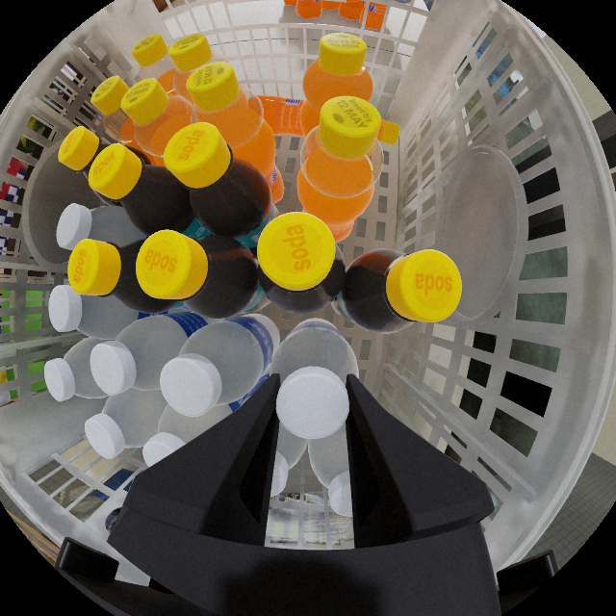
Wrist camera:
Query: How far does the white drink crate seen at (475, 243) lie from the point of view of this shot? Give it in meters.
Result: 0.118 metres
Query: What's the range from the camera to the spot at pixel (121, 357)? Give it in meters.
Result: 0.105 metres
Query: What's the distance to the spot at pixel (400, 271) from the camera position? Give it in meters.
Result: 0.086 metres
Query: What's the depth of the orange bottle seen at (340, 187) in this frame? Give it in meters.
Result: 0.121 metres
Query: Depth-wise, which is further back, the spot at pixel (251, 330) or the spot at pixel (496, 354)?
Result: the spot at pixel (251, 330)
Query: Guess how far the spot at pixel (254, 478) is from the lens. Give it in meters.
Result: 0.077 metres
